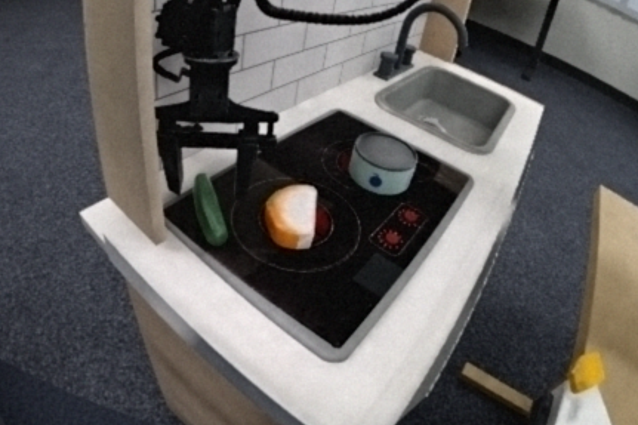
Input: For a 2 in opening, is the food seen at 290,227 narrow enough?
(1) Yes
(2) No
Output: (1)
Input: distance the food seen at 290,227 and the green cucumber seen at 216,228
(1) 2.2 in
(2) 3.1 in
(3) 1.5 in
Output: (1)
